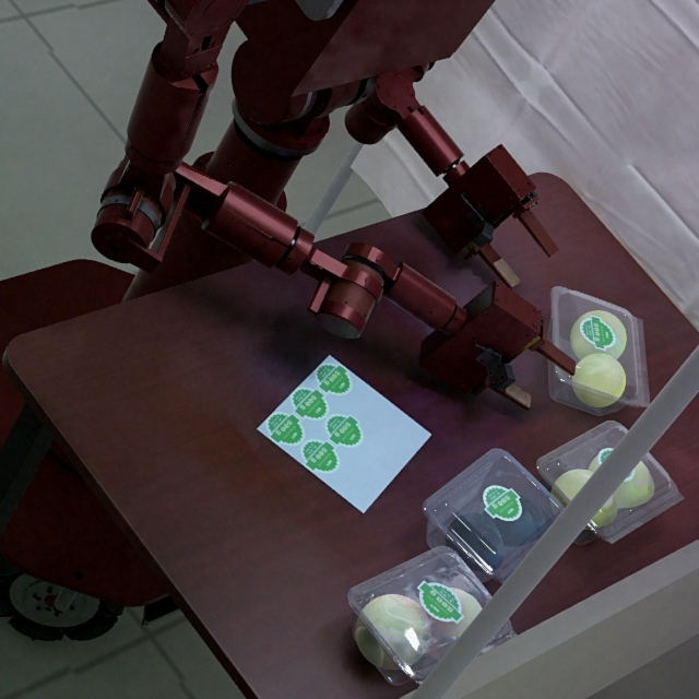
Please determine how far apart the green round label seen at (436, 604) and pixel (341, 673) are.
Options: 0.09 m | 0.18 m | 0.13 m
0.13 m
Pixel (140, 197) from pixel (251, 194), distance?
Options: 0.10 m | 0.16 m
0.16 m
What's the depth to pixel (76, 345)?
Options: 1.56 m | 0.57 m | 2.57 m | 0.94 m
2.57 m
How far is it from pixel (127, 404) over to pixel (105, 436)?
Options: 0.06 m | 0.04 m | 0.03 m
0.06 m
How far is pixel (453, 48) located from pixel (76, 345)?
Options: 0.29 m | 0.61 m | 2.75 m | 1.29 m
0.61 m
